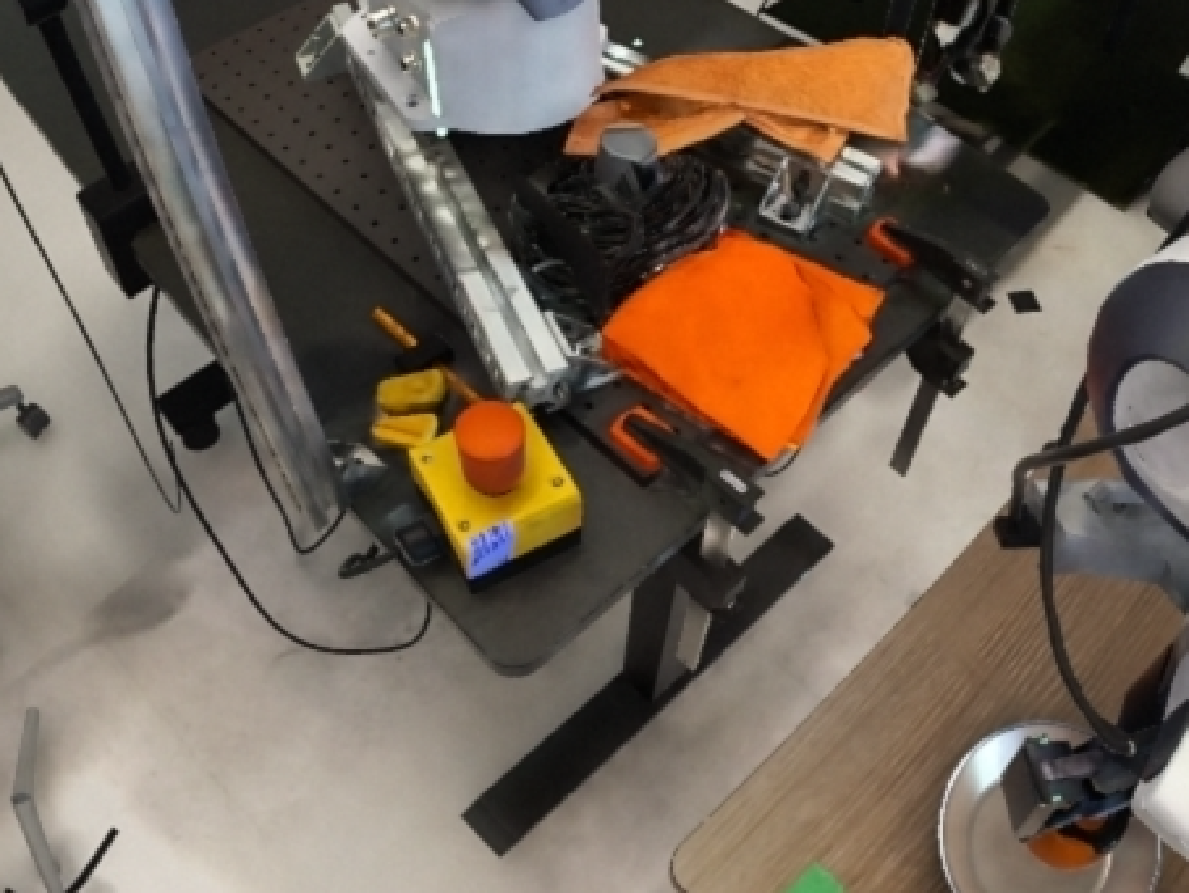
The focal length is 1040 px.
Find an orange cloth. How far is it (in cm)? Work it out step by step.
Position in the image: (800, 323)
Edges: (657, 275), (832, 380)
Span in the image = √((832 - 657)² + (380 - 275)²) = 204 px
True span ≈ 13.6 cm
Distance from the camera = focal length × true span / span in the image = 1040 × 13.6 / 204 = 69.3 cm
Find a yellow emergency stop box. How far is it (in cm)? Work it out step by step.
Position in the image: (498, 496)
Edges: (403, 551), (556, 455)
Span in the image = √((556 - 403)² + (551 - 455)²) = 181 px
True span ≈ 10.1 cm
Distance from the camera = focal length × true span / span in the image = 1040 × 10.1 / 181 = 58.0 cm
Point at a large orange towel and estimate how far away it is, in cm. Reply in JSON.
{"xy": [826, 100], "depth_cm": 75.8}
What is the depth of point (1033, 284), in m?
1.747
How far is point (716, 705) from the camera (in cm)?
129.4
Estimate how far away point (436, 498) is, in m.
0.553
